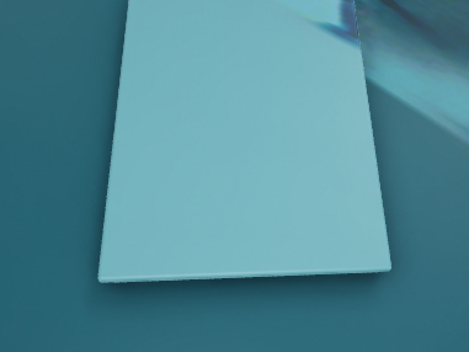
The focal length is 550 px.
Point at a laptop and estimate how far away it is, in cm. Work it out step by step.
Location: (202, 169)
Edge pixels: (114, 129), (371, 122)
Size in pixels = sqrt((371 - 114)^2 + (129 - 122)^2) = 257 px
Actual size: about 23.9 cm
Depth = focal length * actual size / size in pixels = 550 * 23.9 / 257 = 51.1 cm
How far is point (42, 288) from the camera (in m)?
0.463
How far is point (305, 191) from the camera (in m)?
0.483
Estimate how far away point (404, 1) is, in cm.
62.6
